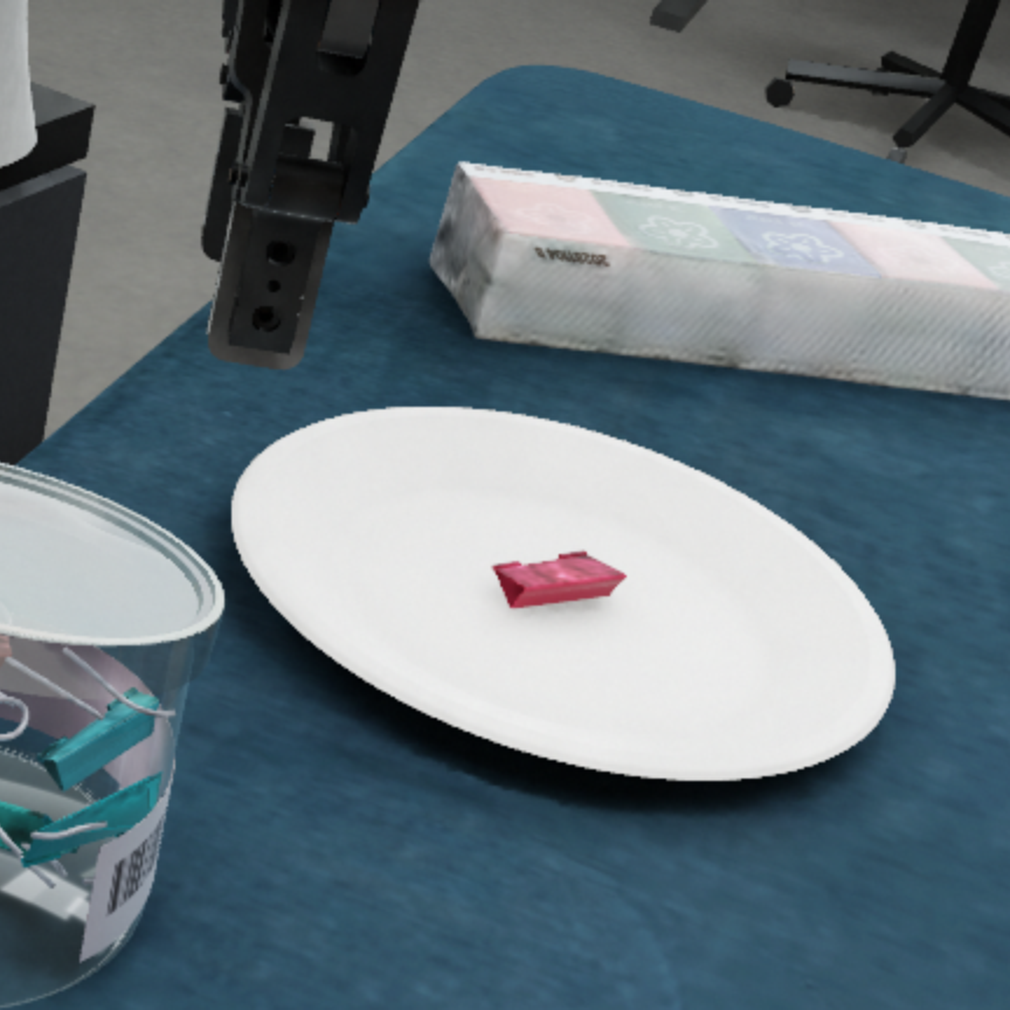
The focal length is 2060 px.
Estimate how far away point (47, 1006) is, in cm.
44.1
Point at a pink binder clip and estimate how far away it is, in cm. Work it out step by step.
Location: (524, 578)
Edge pixels: (500, 585), (616, 570)
Apparent size = √((616 - 500)² + (585 - 570)²) = 117 px
Actual size ≈ 3.7 cm
Depth = focal length · actual size / apparent size = 2060 · 3.7 / 117 = 65.1 cm
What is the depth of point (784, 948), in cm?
51.0
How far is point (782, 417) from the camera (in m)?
0.804
